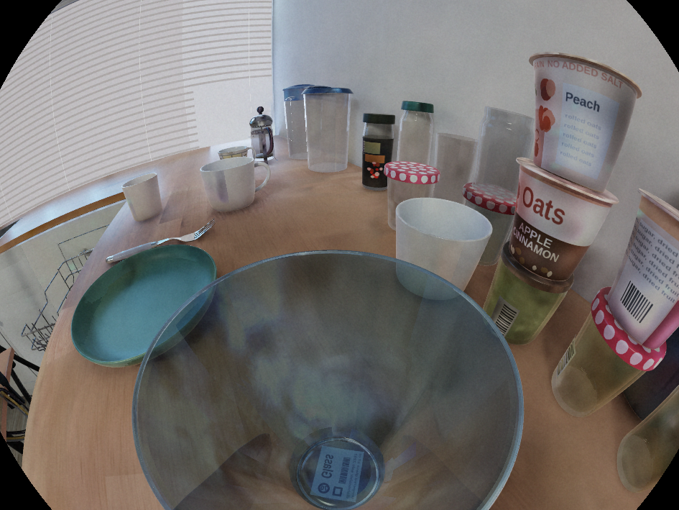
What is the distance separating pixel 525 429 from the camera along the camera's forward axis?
132 mm

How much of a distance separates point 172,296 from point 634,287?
40.0 centimetres

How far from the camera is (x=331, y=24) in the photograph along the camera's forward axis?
1.979ft

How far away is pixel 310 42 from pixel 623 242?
1060 millimetres

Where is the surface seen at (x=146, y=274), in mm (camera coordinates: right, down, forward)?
(-250, 24, 280)

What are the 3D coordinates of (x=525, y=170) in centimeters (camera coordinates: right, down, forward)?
(13.3, -6.1, 15.1)

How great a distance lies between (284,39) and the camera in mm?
974

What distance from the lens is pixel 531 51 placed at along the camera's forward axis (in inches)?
8.30

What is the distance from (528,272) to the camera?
16.9 centimetres

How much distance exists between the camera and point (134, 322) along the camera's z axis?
214 mm

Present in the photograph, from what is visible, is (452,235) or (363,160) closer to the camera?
(452,235)

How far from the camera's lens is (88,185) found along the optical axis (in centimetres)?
89.7

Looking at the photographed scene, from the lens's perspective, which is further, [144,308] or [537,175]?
[144,308]

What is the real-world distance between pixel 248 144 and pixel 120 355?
46.71 inches

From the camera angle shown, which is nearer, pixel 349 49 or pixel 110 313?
pixel 110 313

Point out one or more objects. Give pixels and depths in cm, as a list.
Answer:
- oatmeal tub (546, 218): 14.1 cm
- clear glass (315, 427): 12.3 cm
- empty jar (499, 178): 24.7 cm
- clear bottle (409, 139): 40.0 cm
- green jar (509, 302): 18.8 cm
- small jar (615, 363): 9.2 cm

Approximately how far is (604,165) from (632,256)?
2.40 inches

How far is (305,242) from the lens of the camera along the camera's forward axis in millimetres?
355
